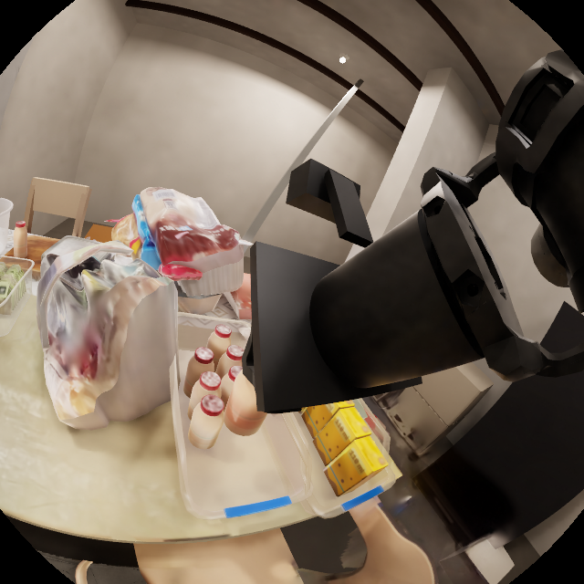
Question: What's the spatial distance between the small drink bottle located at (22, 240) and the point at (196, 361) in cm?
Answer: Approximately 49.5 centimeters.

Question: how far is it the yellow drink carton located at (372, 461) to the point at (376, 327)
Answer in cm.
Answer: That's roughly 25.7 centimeters.

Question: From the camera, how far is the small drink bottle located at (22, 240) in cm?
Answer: Roughly 30.1 centimeters from the viewpoint.

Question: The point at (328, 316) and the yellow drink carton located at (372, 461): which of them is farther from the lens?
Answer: The yellow drink carton located at (372, 461) is farther.

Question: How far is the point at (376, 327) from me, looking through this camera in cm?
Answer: 7.3 centimeters.

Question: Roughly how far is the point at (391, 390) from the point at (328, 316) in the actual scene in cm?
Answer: My estimate is 5.6 centimeters.

